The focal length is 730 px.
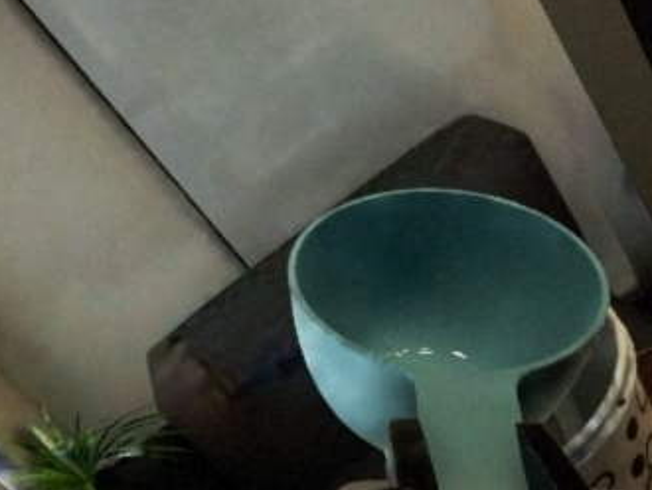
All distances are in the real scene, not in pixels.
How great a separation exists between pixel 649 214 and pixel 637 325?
0.60 metres

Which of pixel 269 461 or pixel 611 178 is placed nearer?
pixel 269 461

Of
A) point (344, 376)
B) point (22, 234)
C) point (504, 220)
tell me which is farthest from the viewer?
point (22, 234)

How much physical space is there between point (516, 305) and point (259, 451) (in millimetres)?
1368

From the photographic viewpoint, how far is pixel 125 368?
5.721 ft

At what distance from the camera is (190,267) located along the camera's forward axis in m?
1.70

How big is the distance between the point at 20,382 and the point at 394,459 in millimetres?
1742

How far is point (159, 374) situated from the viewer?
4.978 feet

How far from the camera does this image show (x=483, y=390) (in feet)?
0.54

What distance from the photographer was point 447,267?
0.26m

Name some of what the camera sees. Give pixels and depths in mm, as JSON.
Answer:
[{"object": "green plant", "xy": [70, 473], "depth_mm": 1413}]

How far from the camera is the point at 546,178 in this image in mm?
1488

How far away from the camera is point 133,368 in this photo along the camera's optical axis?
68.82 inches

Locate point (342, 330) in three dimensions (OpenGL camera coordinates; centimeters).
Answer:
(0.6, -3.0, -24.7)

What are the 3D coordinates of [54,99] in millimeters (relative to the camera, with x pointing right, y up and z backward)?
(-563, 300, -1522)

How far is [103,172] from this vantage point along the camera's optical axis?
158.9cm

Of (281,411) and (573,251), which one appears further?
(281,411)

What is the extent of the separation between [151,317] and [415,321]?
1.53 metres
